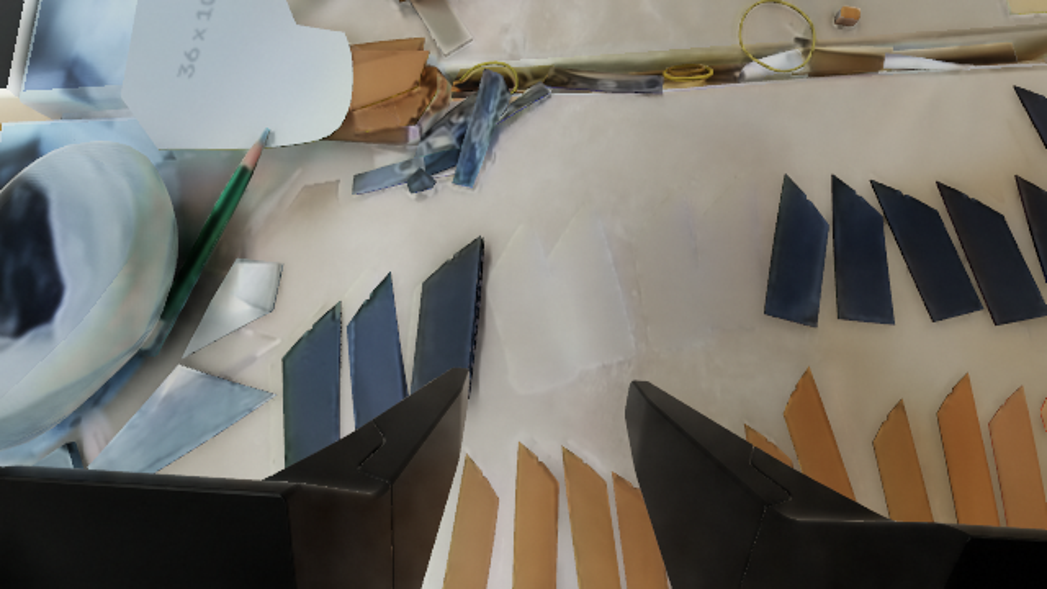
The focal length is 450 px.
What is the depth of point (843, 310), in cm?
19.3
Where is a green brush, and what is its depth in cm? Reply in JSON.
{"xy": [193, 257], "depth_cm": 18.6}
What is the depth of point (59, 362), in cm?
14.8
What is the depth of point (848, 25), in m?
0.22
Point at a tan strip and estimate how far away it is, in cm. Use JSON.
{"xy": [980, 499], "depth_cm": 17.9}
